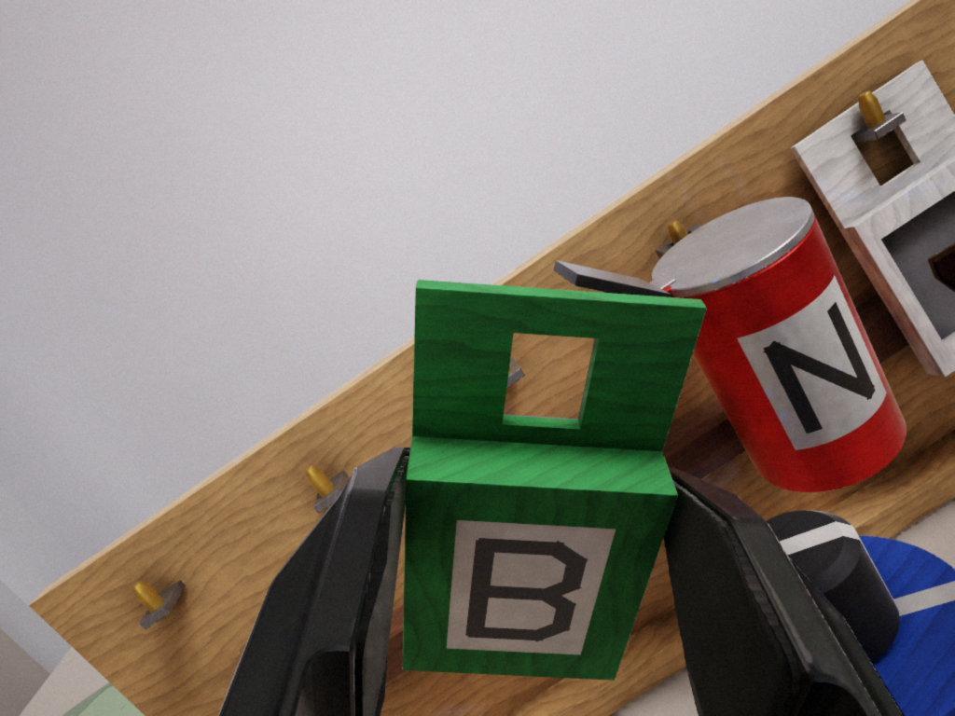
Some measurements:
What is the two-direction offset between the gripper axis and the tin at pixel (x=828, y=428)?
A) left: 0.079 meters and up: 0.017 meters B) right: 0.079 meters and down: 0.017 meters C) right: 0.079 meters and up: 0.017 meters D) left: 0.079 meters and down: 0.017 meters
B)

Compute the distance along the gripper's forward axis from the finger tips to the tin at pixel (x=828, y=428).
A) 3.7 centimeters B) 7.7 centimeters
A)

